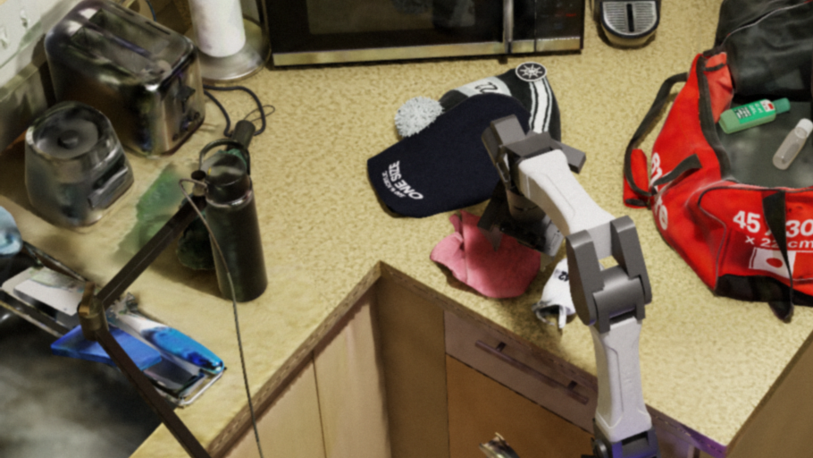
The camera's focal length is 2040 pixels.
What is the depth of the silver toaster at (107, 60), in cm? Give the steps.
Real size ~ 27.6 cm
Endpoints: (54, 24), (202, 124)
Size in the image = sqrt((202 - 54)**2 + (124 - 24)**2) = 179 px
Depth = focal length * real size / size in the image = 2040 * 27.6 / 179 = 314.5 cm
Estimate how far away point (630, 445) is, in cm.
278.5
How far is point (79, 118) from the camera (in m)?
3.121
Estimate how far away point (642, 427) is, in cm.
277.2
